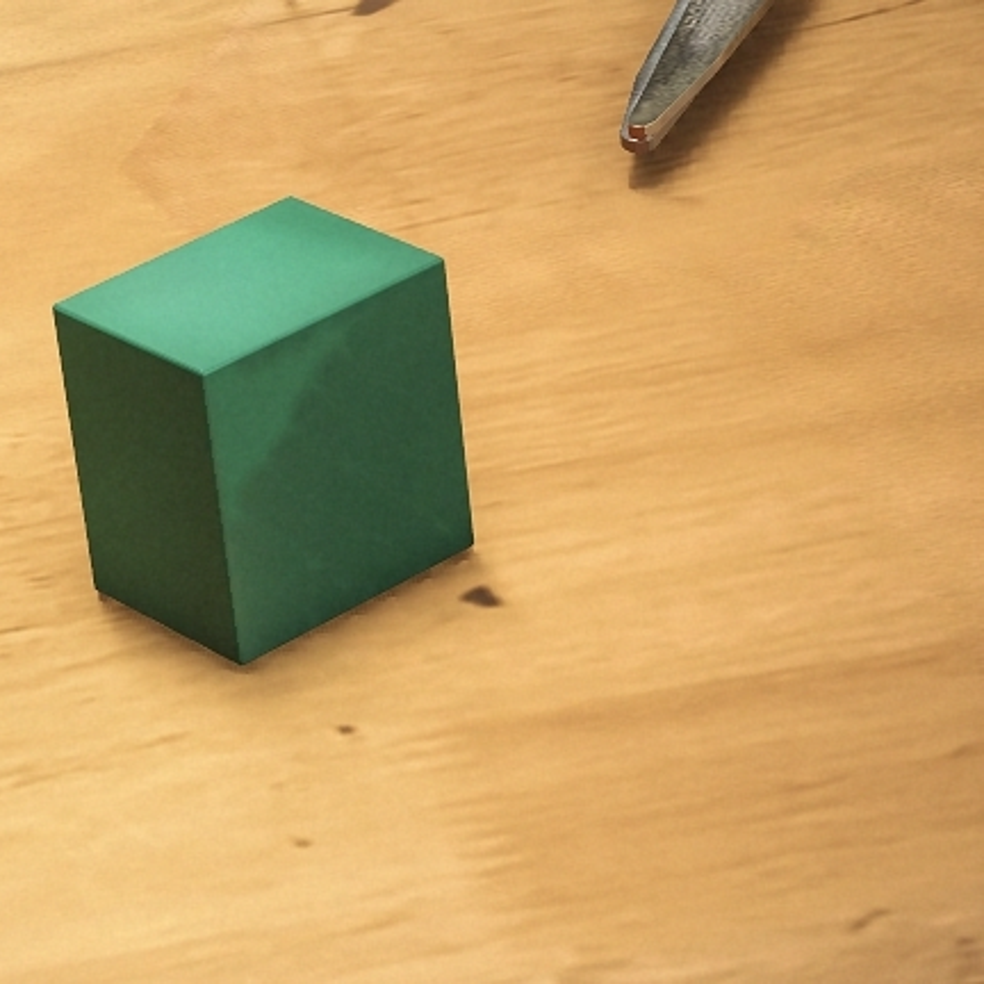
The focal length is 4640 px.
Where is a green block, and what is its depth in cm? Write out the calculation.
Location: (251, 379)
Endpoints: (238, 218), (301, 635)
Size in the image = sqrt((301 - 238)^2 + (635 - 218)^2) = 422 px
Physical size ≈ 4.5 cm
Depth = focal length * physical size / size in the image = 4640 * 4.5 / 422 = 49.5 cm
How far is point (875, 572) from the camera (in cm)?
47.9
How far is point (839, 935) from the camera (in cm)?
42.3
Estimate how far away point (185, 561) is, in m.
0.478
